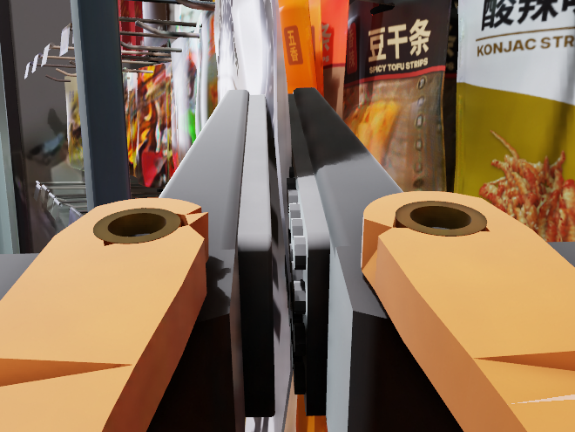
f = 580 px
<question>Where along the depth axis is the spot at (38, 40), counting from the camera?</question>
<answer>It's 148.7 centimetres away.</answer>
<question>Depth comparison between the spot at (79, 50) and the spot at (235, 85): which is farther?</question>
<answer>The spot at (79, 50).</answer>
<question>The spot at (252, 85) — depth?</question>
<answer>The spot at (252, 85) sits about 11.9 centimetres away.</answer>
<question>how far is the spot at (38, 40) from the spot at (49, 207) in real life</question>
<answer>My estimate is 52.8 centimetres.</answer>
